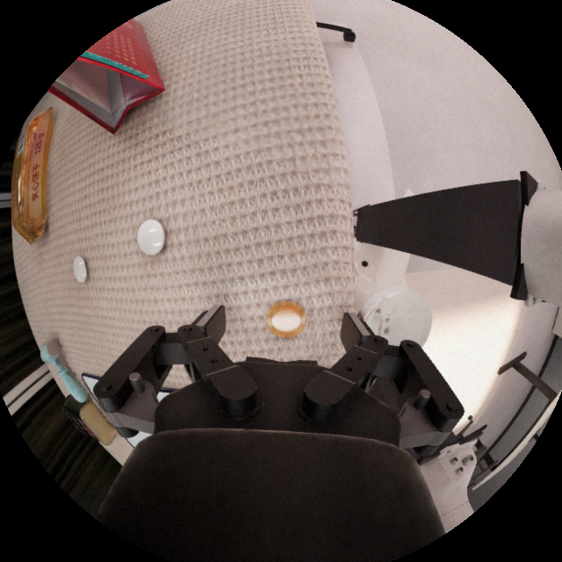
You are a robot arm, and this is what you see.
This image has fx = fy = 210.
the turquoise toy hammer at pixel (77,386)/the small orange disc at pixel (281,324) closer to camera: The small orange disc.
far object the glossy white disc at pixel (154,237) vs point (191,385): The glossy white disc at pixel (154,237).
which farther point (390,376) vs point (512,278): Point (512,278).
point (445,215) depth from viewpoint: 0.286 m.
